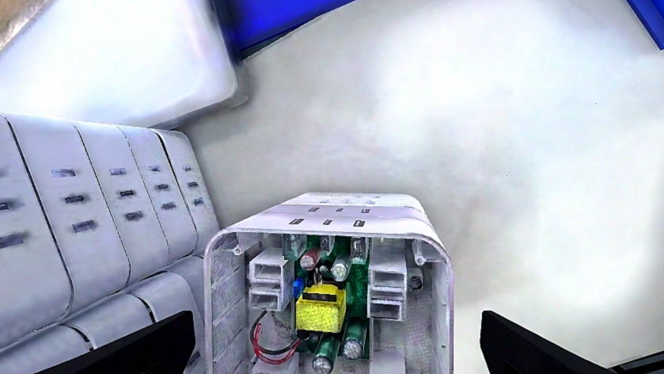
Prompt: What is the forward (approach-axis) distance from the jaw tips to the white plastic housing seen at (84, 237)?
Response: 2.9 cm

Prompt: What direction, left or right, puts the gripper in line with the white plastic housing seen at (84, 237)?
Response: left

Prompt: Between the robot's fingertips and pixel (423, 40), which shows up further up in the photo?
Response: pixel (423, 40)

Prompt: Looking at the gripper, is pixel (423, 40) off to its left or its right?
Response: right

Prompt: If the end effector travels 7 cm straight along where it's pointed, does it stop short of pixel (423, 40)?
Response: yes

